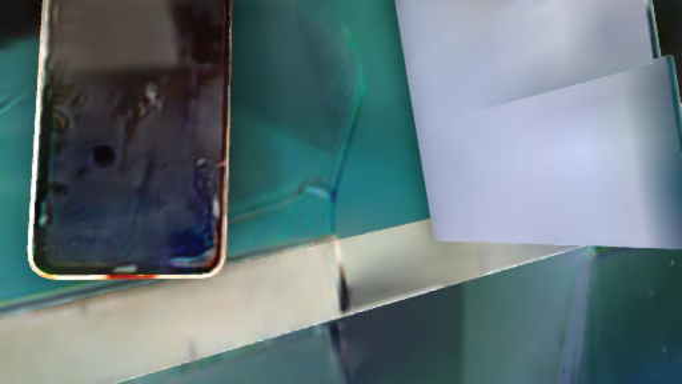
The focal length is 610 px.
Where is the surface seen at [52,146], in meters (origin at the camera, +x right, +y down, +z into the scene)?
(-0.111, -0.018, 0.235)

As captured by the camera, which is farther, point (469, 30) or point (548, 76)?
point (469, 30)

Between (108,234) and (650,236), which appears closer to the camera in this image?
(650,236)

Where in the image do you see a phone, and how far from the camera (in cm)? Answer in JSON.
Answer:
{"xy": [165, 84], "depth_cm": 25.7}

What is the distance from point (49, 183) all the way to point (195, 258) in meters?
0.063

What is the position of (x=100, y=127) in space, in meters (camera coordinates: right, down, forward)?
(-0.096, -0.026, 0.244)

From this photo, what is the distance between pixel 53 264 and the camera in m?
0.231

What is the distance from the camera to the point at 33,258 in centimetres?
22.8

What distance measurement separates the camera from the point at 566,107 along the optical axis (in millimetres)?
231

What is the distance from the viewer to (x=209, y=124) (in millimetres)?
263

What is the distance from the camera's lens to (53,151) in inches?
9.26

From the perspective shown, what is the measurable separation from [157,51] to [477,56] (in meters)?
0.138

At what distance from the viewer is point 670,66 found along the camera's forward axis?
0.193 m

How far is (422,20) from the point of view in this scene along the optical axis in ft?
0.993

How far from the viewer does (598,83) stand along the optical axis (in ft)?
0.710

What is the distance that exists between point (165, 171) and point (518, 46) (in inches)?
6.03

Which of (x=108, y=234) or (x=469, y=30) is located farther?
(x=469, y=30)

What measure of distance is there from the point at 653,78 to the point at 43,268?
22.4cm
